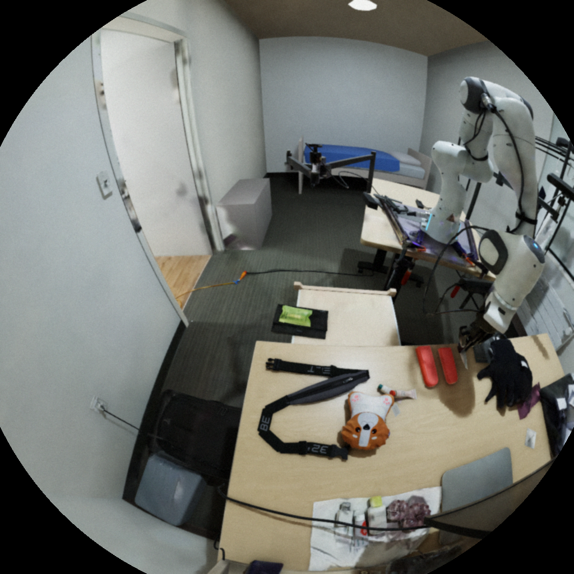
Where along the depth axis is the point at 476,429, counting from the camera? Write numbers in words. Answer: Three hundred twenty-one millimetres.
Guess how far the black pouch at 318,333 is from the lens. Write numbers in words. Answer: Six hundred fifty-three millimetres.
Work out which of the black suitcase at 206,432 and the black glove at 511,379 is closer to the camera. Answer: The black glove.
